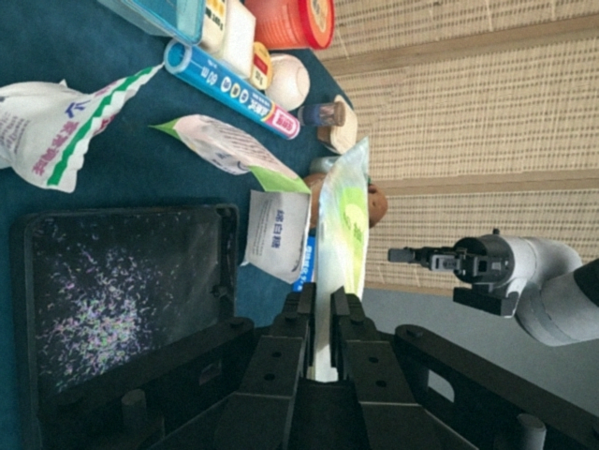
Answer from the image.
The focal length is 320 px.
The plastic wrap roll box seen at (x=205, y=71) lies ahead of the gripper tips, along the gripper axis, by 275 mm.
Viewed through the wrist-mounted camera, the plastic wrap roll box seen at (x=205, y=71) is displaced vertically from the gripper's boresight by 185 mm up.
The TCP must translate sideways to align with the plastic wrap roll box seen at (x=205, y=71), by 150 mm left.
